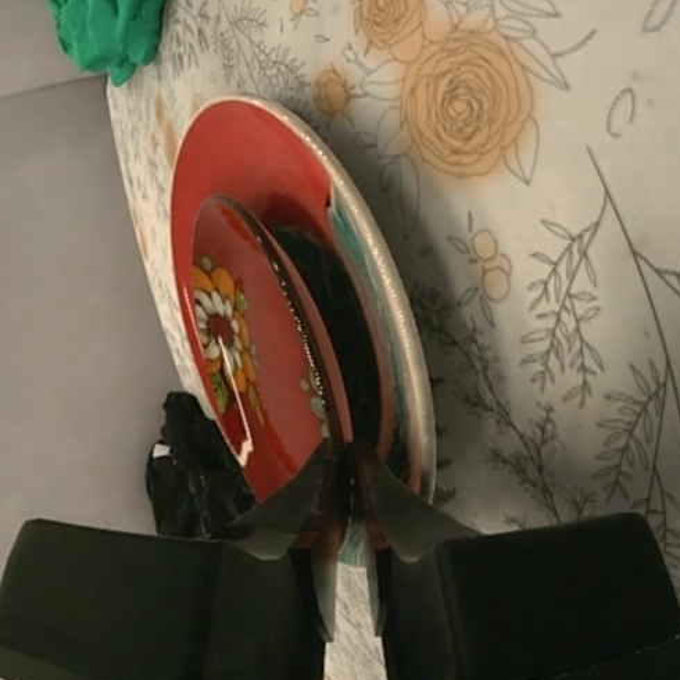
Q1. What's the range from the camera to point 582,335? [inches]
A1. 3.6 inches

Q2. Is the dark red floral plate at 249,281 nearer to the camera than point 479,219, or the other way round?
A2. point 479,219

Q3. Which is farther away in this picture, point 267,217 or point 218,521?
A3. point 218,521

